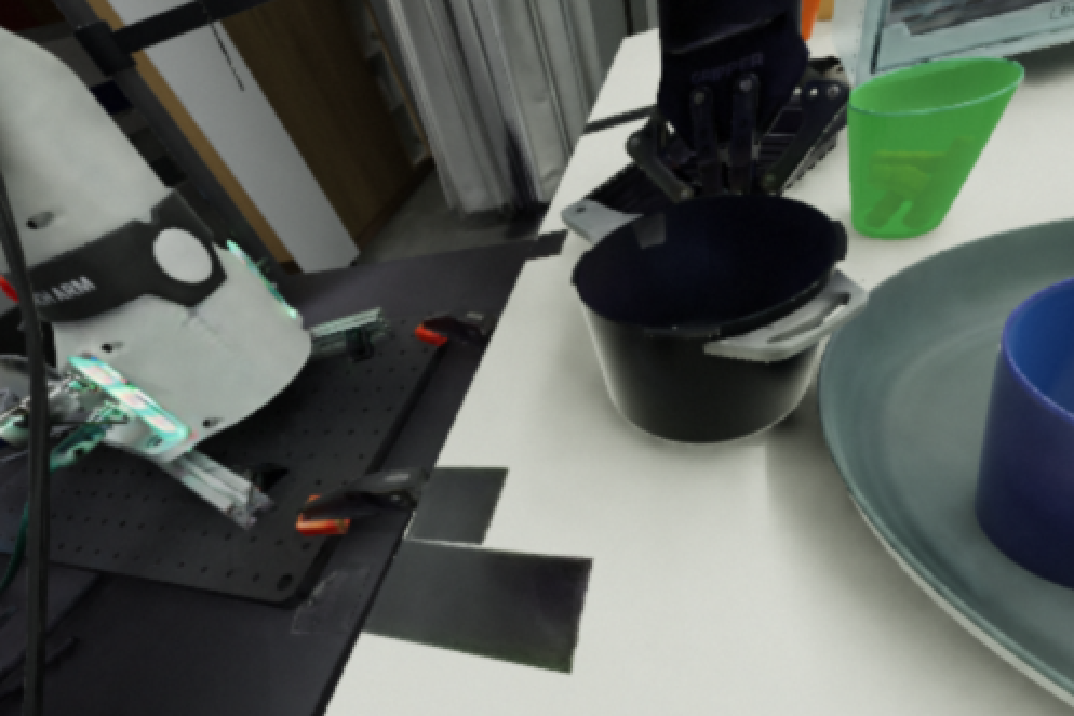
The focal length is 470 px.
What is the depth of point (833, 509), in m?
0.20
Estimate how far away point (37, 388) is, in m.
0.23
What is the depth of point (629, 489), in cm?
23.9
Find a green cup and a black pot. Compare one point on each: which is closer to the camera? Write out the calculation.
Green cup: pixel (962, 107), depth ≈ 24.2 cm
Black pot: pixel (696, 280), depth ≈ 28.4 cm
Depths: 24.2 < 28.4
Closer to the camera: green cup
